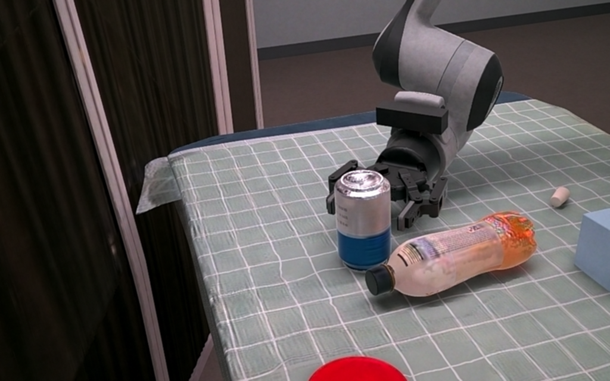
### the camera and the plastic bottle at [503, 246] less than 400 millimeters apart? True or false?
False

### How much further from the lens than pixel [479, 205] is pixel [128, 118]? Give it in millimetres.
215 millimeters

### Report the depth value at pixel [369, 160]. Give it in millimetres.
1054 millimeters

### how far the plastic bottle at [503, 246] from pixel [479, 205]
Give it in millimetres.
180 millimeters

